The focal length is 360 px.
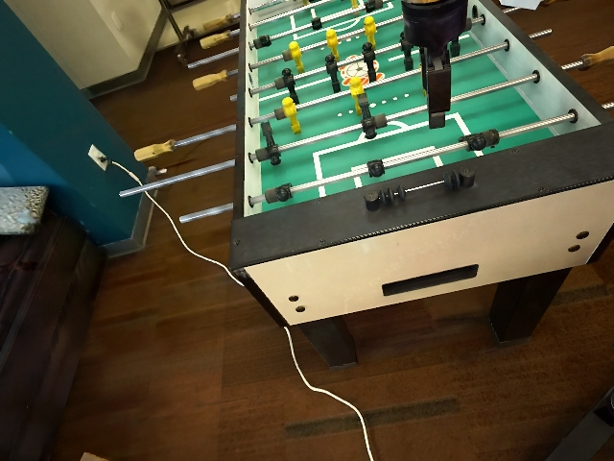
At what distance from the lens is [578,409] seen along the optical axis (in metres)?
1.094

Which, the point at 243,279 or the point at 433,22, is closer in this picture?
the point at 433,22

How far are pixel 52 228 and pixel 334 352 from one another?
1.437 metres

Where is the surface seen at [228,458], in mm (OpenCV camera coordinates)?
(-279, 812, 1280)

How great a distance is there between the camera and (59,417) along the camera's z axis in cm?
151.5

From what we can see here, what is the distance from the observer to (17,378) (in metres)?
1.342

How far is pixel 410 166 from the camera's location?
84.9 cm

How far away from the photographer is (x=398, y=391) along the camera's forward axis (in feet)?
4.121

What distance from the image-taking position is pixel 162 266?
1.903 metres

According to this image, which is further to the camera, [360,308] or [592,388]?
[592,388]

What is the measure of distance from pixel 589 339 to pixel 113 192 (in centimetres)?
215.5

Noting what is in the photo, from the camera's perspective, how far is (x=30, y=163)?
1507mm

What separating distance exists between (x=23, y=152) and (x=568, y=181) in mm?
1820

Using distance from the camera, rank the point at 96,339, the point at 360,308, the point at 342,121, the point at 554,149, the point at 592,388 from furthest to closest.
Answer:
1. the point at 96,339
2. the point at 592,388
3. the point at 342,121
4. the point at 360,308
5. the point at 554,149

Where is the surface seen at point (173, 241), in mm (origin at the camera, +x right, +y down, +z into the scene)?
(-741, 61, 1989)

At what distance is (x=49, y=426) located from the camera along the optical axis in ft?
4.805

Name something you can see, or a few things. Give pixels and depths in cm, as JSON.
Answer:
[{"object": "foosball rod", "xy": [281, 111], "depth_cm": 96.6}, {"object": "black score counter", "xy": [467, 173], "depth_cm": 60.7}]

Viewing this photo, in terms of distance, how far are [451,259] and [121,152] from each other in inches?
76.76
